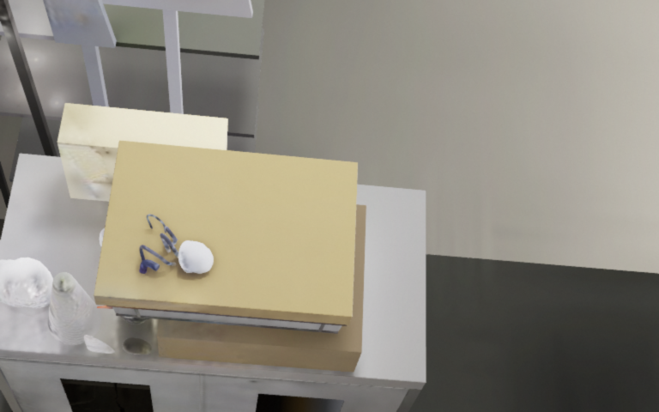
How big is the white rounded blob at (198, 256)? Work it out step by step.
True span ≈ 6.6 cm
Edge pixels: (178, 255), (213, 258)
Span in the image = √((213 − 178)² + (258 − 255)²) = 35 px
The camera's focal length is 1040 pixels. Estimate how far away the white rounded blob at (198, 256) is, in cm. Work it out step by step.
Distance = focal length × true span / span in the image = 1040 × 6.6 / 35 = 196.1 cm
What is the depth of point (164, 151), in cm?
201.8
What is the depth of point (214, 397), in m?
2.300
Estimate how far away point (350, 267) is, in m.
1.944
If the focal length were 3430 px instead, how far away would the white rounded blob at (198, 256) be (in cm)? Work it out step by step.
Distance = focal length × true span / span in the image = 3430 × 6.6 / 35 = 646.8 cm
